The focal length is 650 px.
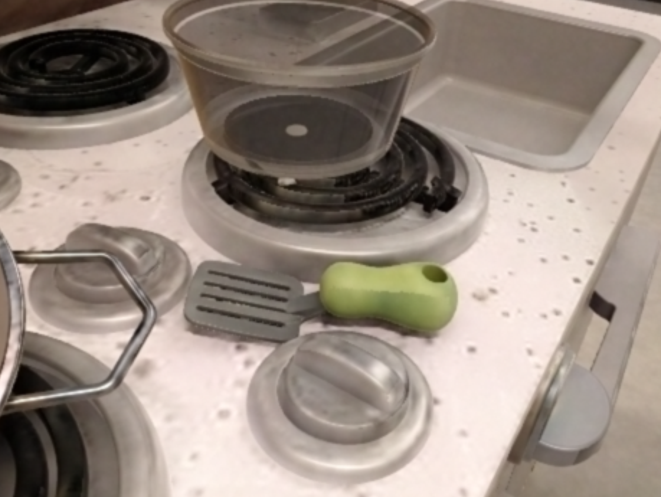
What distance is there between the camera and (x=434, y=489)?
0.169 m

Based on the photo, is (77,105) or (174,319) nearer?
(174,319)

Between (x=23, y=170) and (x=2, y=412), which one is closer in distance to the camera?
(x=2, y=412)

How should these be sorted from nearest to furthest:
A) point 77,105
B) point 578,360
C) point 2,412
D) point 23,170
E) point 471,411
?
point 2,412 < point 471,411 < point 23,170 < point 77,105 < point 578,360

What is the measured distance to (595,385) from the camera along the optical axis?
0.884ft

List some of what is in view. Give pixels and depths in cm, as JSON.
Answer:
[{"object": "stove knob", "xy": [340, 404], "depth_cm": 17.5}, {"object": "clear pot", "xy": [300, 59], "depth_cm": 31.3}, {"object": "green handled spatula", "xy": [392, 290], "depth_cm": 20.6}]

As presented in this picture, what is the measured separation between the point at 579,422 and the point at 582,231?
7.8cm

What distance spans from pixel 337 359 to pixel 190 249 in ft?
0.310

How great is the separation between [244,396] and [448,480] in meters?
0.063

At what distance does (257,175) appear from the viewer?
0.257 metres

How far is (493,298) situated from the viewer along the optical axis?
0.233 metres

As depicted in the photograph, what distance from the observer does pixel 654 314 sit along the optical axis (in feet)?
3.797

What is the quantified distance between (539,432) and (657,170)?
5.132 feet

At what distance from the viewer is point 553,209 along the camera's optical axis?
284 millimetres

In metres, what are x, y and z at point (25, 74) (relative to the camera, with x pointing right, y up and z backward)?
(-0.153, 0.087, -0.326)

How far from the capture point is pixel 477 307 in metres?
0.228

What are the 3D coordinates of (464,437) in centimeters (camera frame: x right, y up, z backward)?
(3.8, -5.4, -18.3)

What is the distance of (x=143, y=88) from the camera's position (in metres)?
0.326
